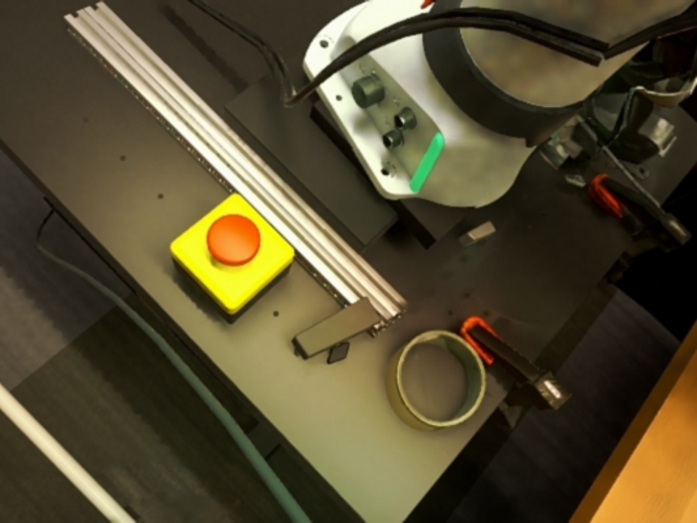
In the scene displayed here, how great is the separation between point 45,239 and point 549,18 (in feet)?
4.204

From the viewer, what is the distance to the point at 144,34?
0.530m

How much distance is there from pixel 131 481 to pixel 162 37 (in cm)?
97.5

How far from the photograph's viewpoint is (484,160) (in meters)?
0.414

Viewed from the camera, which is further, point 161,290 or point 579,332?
point 579,332

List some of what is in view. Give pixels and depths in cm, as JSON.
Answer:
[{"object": "tape roll", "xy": [474, 360], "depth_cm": 48.1}]

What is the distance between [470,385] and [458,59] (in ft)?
0.933

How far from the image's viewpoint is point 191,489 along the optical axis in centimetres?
117.1

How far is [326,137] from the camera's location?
488 millimetres

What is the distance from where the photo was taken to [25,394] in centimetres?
115.9

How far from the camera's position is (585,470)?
1.375 m

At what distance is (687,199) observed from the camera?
42.40 inches

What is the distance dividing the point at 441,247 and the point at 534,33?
0.266m

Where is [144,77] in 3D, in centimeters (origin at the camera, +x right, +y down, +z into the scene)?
(-18.9, -17.0, 49.5)

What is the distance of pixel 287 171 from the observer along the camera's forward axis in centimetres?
47.4

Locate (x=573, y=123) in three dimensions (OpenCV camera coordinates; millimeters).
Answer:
(238, -146, 564)

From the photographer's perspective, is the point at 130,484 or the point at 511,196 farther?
the point at 130,484

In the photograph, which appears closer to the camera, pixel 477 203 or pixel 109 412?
pixel 477 203
